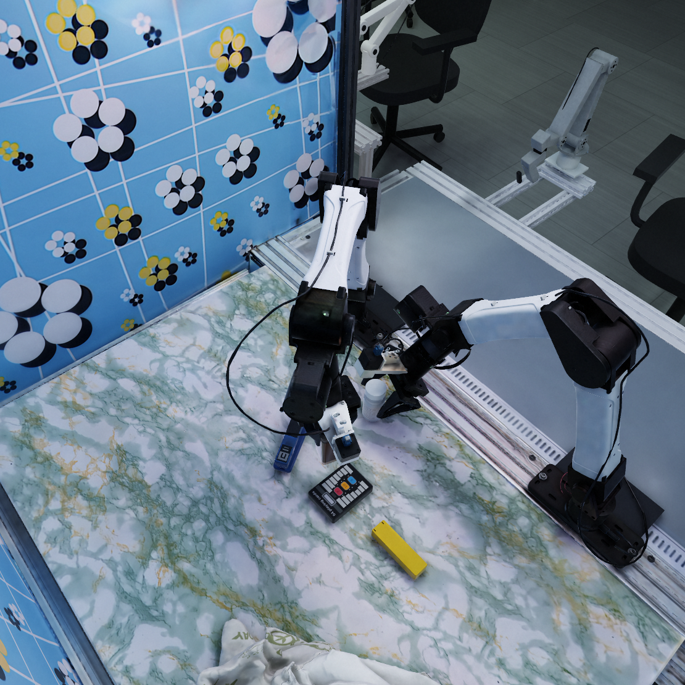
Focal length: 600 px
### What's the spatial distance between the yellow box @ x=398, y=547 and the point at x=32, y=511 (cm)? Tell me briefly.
Straight line: 63.4 cm.

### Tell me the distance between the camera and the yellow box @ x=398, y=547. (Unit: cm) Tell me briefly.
It's 99.3 cm away.

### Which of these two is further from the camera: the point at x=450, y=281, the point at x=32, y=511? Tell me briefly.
The point at x=450, y=281, it's more distant.

